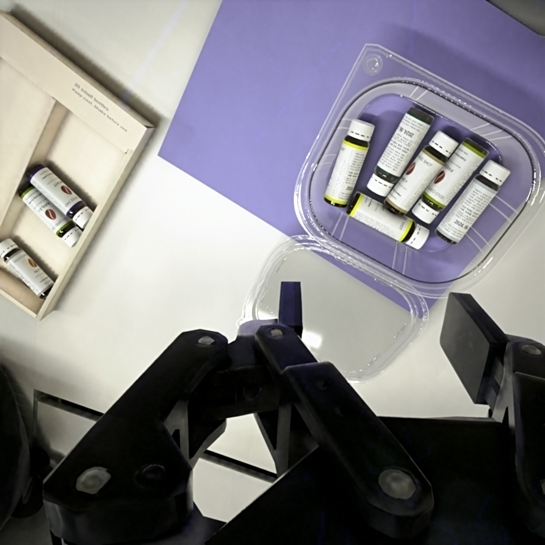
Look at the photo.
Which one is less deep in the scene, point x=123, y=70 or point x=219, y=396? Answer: point x=219, y=396
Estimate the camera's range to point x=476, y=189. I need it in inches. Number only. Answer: 15.9
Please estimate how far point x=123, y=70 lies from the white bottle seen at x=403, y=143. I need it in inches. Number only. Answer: 11.0
